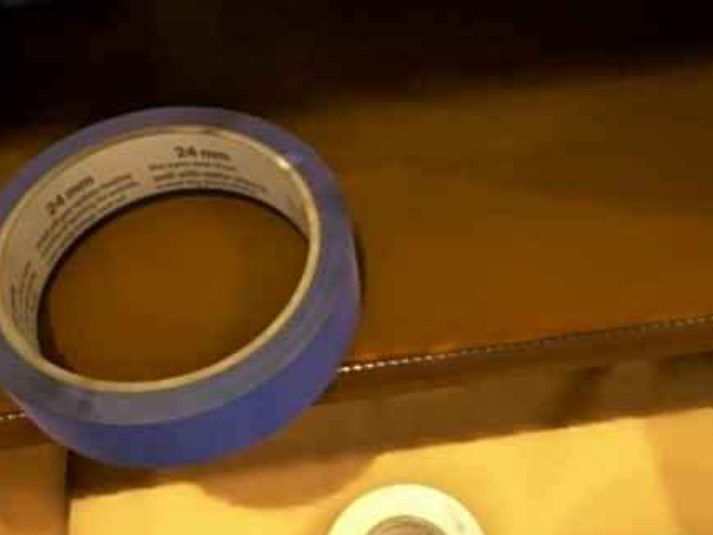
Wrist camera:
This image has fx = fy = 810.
> which one is more distant the spot at (355,139) or the spot at (411,466)
the spot at (411,466)
> Is the spot at (91,426) nearer to the camera than the spot at (459,364), or the other way round?
the spot at (91,426)
> Tell me the distance from the viewpoint to the spot at (332,303). Round it.
7 inches
